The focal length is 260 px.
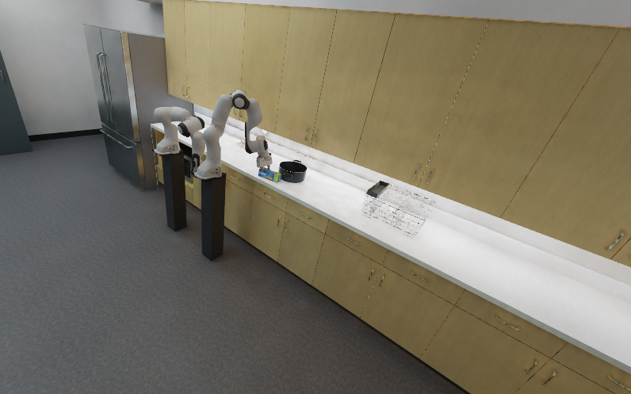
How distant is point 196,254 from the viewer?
2.411 meters

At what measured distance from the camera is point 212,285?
2.151 metres

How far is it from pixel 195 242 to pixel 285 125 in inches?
58.65

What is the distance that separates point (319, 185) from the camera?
2.273 meters

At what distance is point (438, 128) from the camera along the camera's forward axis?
1.585 m

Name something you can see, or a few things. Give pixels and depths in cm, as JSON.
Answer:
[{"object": "drawer", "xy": [237, 177], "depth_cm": 234.1}, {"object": "cabinet door", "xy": [258, 59], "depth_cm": 208.7}]

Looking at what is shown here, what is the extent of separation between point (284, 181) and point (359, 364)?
1454 mm

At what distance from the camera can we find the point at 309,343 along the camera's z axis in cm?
191.9

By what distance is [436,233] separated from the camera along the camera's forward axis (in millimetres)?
1947

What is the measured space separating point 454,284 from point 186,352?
1.725 metres

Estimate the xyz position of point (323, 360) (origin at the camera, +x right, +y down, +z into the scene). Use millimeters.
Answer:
(49, 1130, 1840)

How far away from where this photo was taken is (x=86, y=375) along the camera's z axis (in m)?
1.417

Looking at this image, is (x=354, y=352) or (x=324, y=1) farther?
(x=354, y=352)

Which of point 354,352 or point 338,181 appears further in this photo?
point 338,181

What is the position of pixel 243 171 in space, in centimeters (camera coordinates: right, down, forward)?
(-63.3, -22.3, 222.5)

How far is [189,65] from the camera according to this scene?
8.373ft

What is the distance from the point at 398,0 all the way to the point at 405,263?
1.532 metres

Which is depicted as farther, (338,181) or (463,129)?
(338,181)
